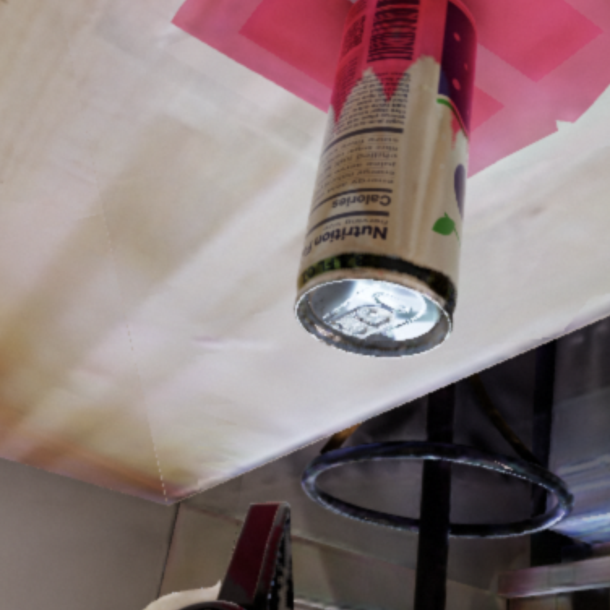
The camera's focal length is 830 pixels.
> 280mm — is the spot at pixel (287,197) closer than that to the camera? Return a boolean.
false
> Give me the direct distance from the slim drink can at pixel (395,190) to the black pole at pixel (433,469). Use mm. Just the number.
769
> What's the camera depth reading for the black pole at pixel (433,469)? Use mm. Just the number.
981
